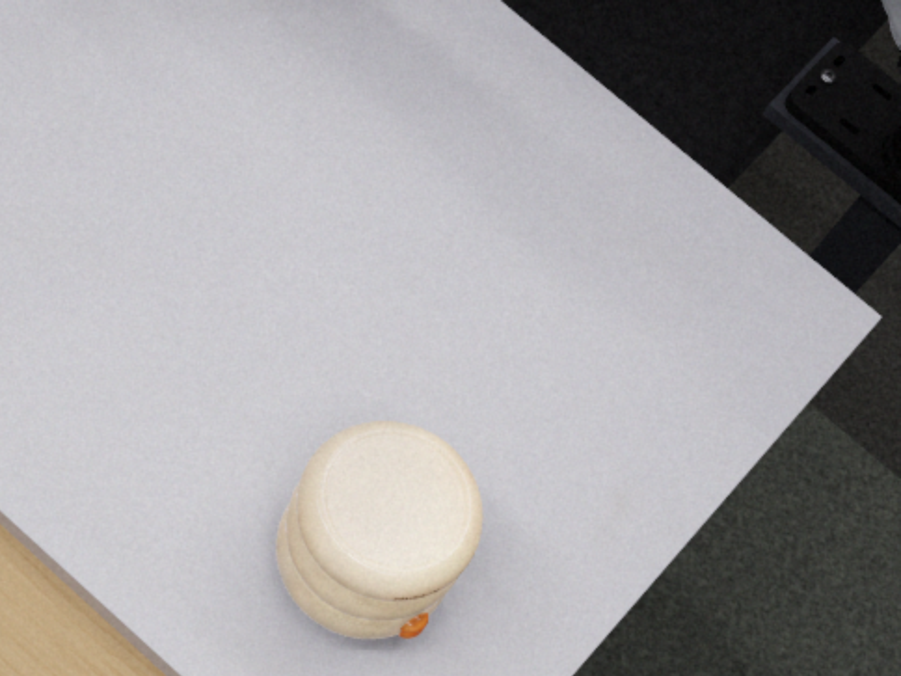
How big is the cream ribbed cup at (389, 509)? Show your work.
Actual size ≈ 12.7 cm
Edge pixels: (329, 631), (428, 432)
Apparent size = √((428 − 329)² + (631 − 432)²) = 222 px
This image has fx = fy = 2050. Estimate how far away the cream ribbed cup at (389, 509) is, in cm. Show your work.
Depth = focal length × actual size / apparent size = 2050 × 12.7 / 222 = 117.3 cm
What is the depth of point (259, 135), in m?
1.302
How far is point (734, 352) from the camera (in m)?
1.302
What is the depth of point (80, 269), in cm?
124.2
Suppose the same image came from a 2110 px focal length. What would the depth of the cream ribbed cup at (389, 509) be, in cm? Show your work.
Depth = focal length × actual size / apparent size = 2110 × 12.7 / 222 = 120.7 cm
